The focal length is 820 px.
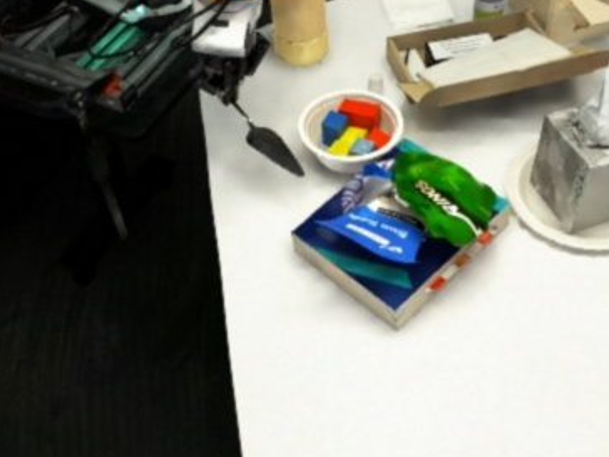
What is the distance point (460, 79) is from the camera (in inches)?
48.45

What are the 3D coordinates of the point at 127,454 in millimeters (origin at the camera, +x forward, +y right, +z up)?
(1805, -373, -480)

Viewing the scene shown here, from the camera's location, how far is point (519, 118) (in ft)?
4.199

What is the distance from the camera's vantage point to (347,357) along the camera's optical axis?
102.4cm

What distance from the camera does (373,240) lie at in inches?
39.42

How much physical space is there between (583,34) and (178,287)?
1163 mm

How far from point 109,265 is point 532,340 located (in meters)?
1.366

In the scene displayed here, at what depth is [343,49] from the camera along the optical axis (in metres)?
1.417

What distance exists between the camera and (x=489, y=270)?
3.588 ft

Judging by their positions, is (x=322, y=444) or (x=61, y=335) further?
(x=61, y=335)

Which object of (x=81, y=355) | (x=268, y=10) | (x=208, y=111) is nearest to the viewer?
(x=208, y=111)

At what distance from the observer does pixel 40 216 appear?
226.2 centimetres

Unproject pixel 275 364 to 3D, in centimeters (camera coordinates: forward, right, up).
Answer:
(102.6, -3.5, -16.7)

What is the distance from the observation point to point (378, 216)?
1.029m

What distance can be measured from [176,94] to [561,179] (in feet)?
2.095

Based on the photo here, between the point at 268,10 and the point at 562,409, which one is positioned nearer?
the point at 562,409

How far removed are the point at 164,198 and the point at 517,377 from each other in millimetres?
1462
